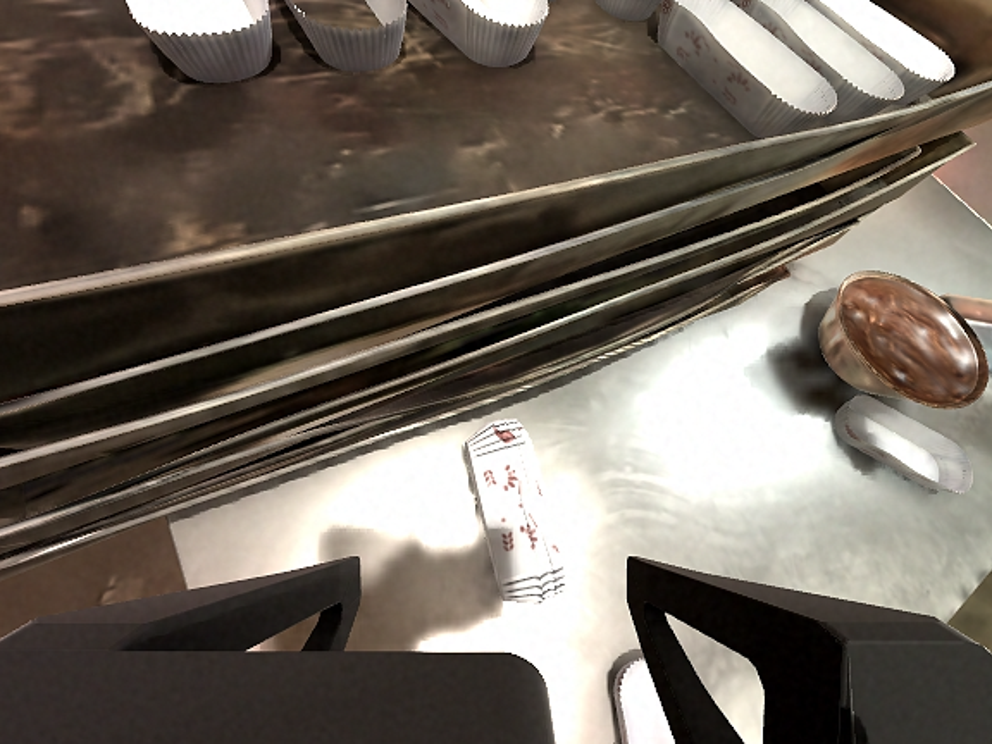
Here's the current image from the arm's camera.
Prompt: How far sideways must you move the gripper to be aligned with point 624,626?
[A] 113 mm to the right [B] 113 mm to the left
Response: A

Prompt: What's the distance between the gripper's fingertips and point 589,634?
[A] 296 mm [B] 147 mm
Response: A

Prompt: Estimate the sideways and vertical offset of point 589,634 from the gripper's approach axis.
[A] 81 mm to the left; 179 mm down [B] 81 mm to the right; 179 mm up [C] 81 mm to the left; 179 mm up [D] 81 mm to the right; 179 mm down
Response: D

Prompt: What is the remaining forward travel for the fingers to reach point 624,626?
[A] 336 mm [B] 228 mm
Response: B

